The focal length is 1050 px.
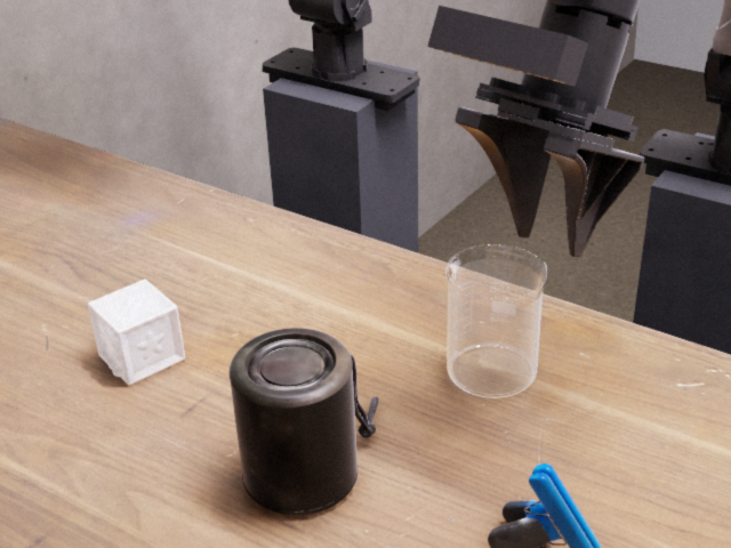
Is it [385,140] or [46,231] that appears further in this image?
[385,140]

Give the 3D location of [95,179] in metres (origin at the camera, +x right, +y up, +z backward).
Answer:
(-0.286, 0.100, -1.115)

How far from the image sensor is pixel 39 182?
3.658ft

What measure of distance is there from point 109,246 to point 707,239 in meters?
0.594

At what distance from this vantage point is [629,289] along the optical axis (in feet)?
7.971

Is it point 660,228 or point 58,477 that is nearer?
point 58,477

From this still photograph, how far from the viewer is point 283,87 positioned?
130.7cm

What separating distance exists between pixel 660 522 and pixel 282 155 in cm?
78.4

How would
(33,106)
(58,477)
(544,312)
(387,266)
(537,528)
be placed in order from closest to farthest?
(537,528) < (58,477) < (544,312) < (387,266) < (33,106)

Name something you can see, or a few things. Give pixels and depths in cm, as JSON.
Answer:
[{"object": "black speaker", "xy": [281, 370], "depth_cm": 67.7}, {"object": "white box", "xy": [141, 349], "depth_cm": 82.0}, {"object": "clear beaker", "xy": [497, 354], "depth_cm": 77.2}, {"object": "blue bag clip", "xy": [570, 524], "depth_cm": 64.0}]

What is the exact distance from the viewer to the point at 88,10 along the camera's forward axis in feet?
5.217

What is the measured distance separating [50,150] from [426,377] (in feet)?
1.896

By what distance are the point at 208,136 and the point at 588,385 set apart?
1.221 metres

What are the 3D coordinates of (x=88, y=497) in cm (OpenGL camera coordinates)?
(-19.1, -15.4, -72.6)

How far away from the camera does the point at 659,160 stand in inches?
42.97

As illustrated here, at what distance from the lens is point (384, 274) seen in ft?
3.103

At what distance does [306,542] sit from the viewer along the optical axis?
68.6 cm

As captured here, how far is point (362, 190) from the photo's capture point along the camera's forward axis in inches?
51.32
